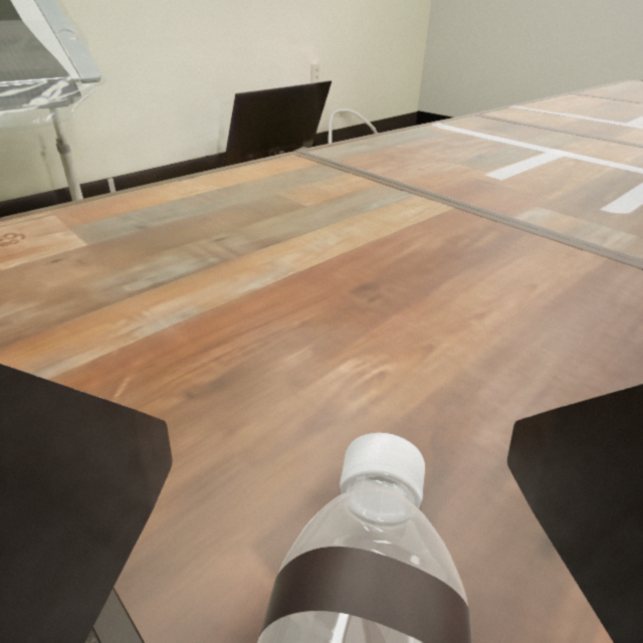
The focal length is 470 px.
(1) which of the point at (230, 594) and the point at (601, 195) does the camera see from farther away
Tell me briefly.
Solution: The more distant is the point at (601, 195).
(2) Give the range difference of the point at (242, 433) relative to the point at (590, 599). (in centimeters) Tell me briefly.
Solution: By about 16.5 cm.
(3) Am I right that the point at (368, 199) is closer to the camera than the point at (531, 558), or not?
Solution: nope
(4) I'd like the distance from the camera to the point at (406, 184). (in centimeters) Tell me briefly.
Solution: Estimated at 56.5 cm.
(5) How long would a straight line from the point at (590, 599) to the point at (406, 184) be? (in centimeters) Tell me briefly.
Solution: It's about 53.8 cm.
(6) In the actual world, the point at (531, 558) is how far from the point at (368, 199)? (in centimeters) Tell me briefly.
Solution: My estimate is 40.8 cm.
